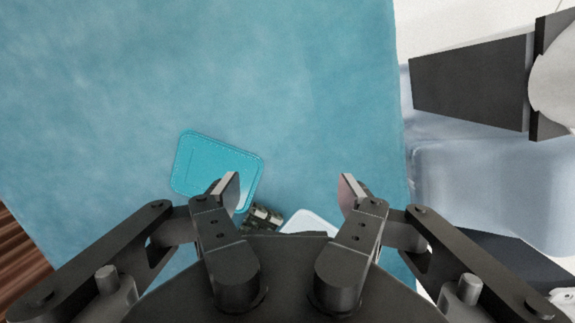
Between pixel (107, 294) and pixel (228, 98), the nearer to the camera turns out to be pixel (107, 294).
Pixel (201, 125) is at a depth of 351 millimetres.
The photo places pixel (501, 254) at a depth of 548 millimetres.
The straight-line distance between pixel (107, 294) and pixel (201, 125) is 313 millimetres.
